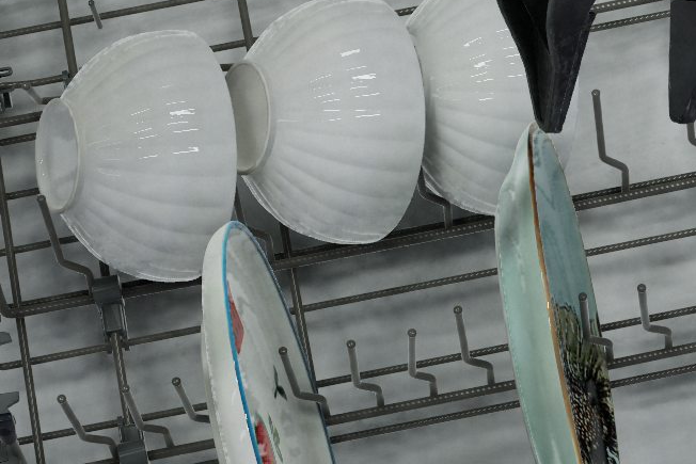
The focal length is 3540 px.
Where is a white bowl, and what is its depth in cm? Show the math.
Pixel: (145, 155)
Opposite edges: (136, 34), (136, 277)
Span in pixels = 277 − 34 = 243 px
Actual span ≈ 11.4 cm
Distance from the camera = focal length × actual span ÷ span in pixels = 3540 × 11.4 ÷ 243 = 166.1 cm
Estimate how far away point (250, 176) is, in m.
1.665
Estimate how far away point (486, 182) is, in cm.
166.2
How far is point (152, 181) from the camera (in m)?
1.629
